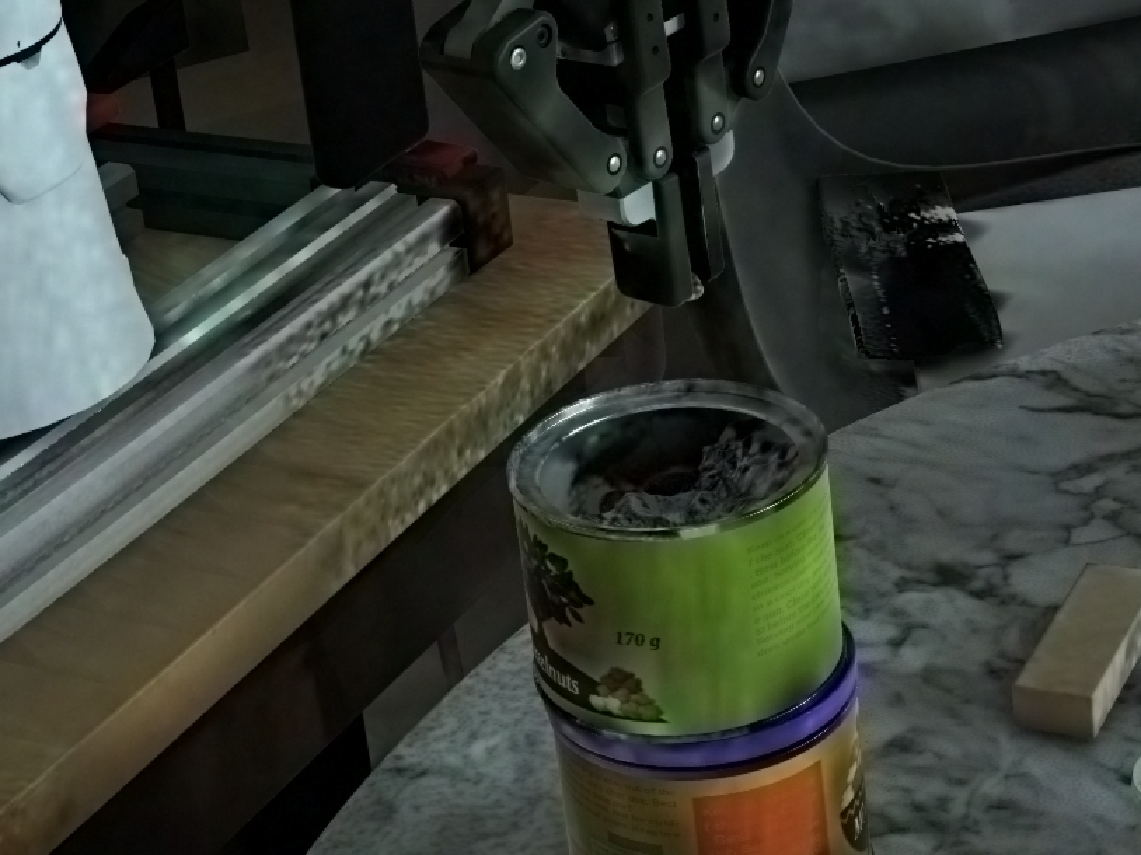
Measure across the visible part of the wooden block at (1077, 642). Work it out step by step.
Real span ~ 2.9 cm
Opposite edges: (1047, 626), (1130, 672)
Span in pixels = sqrt((1130 - 1047)**2 + (672 - 626)**2) = 95 px
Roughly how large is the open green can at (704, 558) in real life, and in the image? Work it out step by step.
Real span ~ 8.2 cm
Opposite edges: (524, 578), (835, 544)
Span in pixels = sqrt((835 - 524)**2 + (578 - 544)**2) = 313 px
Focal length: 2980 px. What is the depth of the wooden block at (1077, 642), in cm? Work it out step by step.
Depth = focal length * real span / span in pixels = 2980 * 2.9 / 95 = 91.0 cm
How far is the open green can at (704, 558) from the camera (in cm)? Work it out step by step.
Depth = focal length * real span / span in pixels = 2980 * 8.2 / 313 = 78.1 cm
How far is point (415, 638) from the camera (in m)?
1.193
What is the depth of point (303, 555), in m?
1.107
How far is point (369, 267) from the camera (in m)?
1.252
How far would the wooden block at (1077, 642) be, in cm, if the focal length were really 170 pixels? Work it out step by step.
Depth = focal length * real span / span in pixels = 170 * 2.9 / 95 = 5.2 cm
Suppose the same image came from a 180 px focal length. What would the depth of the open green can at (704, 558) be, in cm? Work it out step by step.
Depth = focal length * real span / span in pixels = 180 * 8.2 / 313 = 4.7 cm
